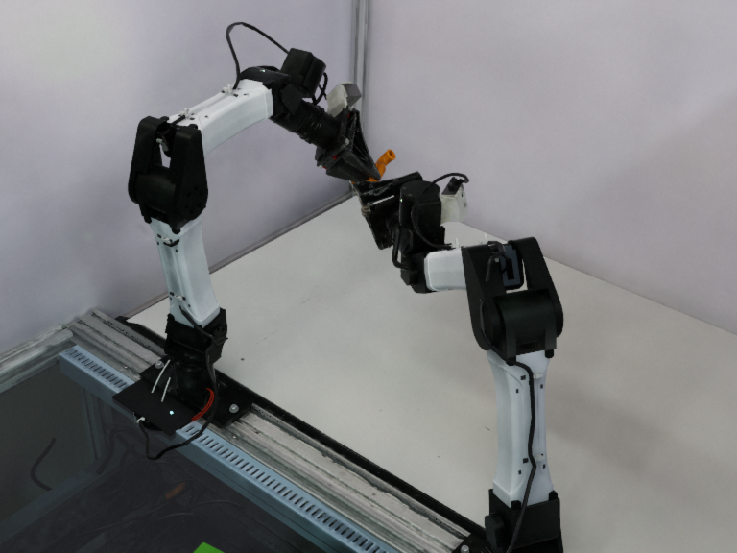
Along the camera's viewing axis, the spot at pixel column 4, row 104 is 1.4m out.
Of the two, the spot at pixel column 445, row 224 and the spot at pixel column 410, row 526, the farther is the spot at pixel column 445, row 224.
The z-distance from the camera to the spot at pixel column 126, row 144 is 1.6m.
